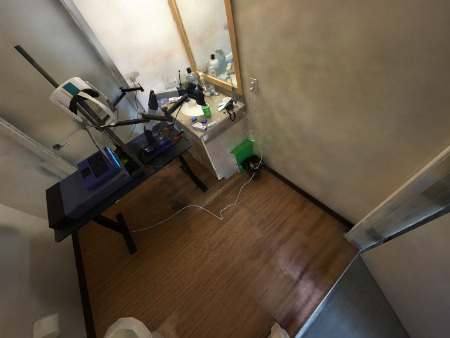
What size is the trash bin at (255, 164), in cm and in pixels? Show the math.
Real span ≈ 27.2 cm
Edges: (248, 157), (260, 175)
Span in the image = √((260 − 248)² + (175 − 157)²) = 22 px
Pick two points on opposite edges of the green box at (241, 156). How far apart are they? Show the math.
Real span ≈ 28.4 cm
Edges: (234, 163), (253, 148)
Span in the image = √((253 − 234)² + (163 − 148)²) = 24 px
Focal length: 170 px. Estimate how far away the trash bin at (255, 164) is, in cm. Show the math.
Distance = focal length × real span ÷ span in the image = 170 × 27.2 ÷ 22 = 210.2 cm
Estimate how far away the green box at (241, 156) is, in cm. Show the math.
Distance = focal length × real span ÷ span in the image = 170 × 28.4 ÷ 24 = 201.2 cm
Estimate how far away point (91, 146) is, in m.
1.83
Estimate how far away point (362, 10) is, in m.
0.66
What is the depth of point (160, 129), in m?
1.69
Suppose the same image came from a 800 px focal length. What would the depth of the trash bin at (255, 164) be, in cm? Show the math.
Distance = focal length × real span ÷ span in the image = 800 × 27.2 ÷ 22 = 989.1 cm
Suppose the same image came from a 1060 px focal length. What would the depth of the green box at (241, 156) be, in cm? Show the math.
Distance = focal length × real span ÷ span in the image = 1060 × 28.4 ÷ 24 = 1254.3 cm
